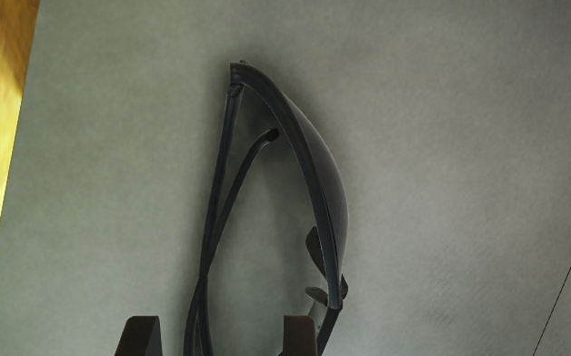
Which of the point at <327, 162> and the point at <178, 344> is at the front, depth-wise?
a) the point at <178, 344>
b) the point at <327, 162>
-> b)
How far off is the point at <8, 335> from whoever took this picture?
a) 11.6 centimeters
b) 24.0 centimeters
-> b)
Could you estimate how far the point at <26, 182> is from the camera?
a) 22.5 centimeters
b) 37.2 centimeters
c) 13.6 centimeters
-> a)
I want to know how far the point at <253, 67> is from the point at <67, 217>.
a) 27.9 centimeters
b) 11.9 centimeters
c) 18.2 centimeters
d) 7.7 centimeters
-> d)
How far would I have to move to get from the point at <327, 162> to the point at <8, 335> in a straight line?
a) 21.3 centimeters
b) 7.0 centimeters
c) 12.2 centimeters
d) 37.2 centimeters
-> c)
